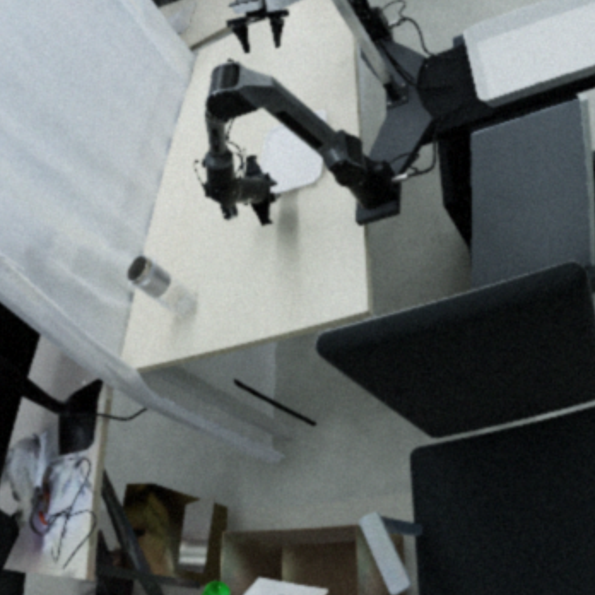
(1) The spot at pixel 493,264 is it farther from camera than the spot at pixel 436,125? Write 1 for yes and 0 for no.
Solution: 1
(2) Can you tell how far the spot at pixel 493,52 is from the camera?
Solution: 3.9 feet.
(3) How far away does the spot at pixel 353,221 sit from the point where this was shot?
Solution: 4.0 feet.
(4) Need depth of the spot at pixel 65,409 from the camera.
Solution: 4.4 feet.
